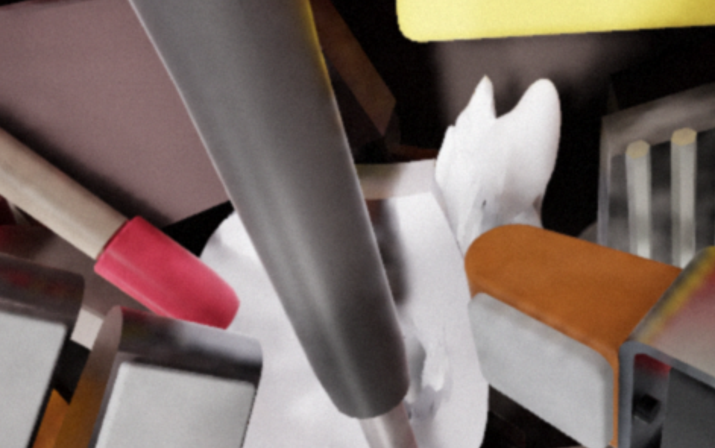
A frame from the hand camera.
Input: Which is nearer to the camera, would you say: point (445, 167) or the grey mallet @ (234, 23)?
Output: the grey mallet @ (234, 23)
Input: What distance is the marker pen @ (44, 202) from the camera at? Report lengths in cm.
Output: 12.6 cm
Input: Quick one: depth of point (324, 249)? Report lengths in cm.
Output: 9.4 cm
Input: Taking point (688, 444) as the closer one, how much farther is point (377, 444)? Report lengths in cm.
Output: 4.7 cm
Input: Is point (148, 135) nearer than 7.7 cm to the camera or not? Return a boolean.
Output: false
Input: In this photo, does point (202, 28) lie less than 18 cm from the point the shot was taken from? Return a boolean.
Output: true
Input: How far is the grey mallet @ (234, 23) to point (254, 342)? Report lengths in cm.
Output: 7.0 cm
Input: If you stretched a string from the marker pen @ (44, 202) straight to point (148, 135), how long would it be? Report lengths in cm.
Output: 2.6 cm
